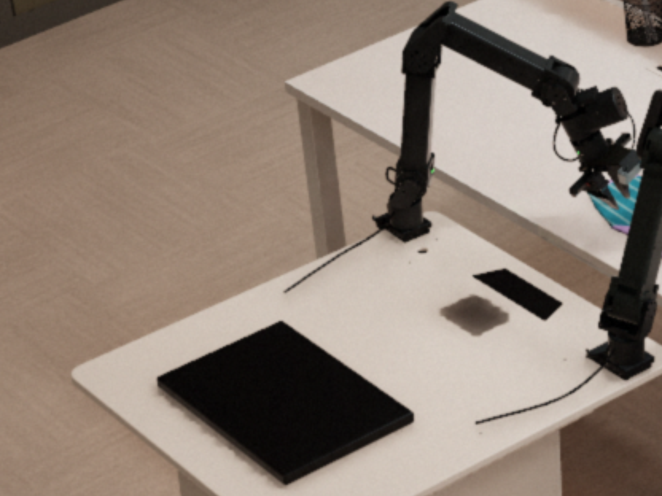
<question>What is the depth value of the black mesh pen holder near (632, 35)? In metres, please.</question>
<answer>5.14</answer>
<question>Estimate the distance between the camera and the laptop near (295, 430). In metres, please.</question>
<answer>4.01</answer>
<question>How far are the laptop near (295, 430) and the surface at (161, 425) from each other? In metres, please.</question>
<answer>0.24</answer>
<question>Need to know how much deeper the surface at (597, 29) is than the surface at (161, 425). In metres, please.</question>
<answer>1.10</answer>
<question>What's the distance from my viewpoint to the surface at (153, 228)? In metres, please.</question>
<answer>6.16</answer>
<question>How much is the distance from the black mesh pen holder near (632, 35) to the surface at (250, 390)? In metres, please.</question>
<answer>1.45</answer>
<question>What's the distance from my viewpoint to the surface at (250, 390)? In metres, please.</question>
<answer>4.11</answer>
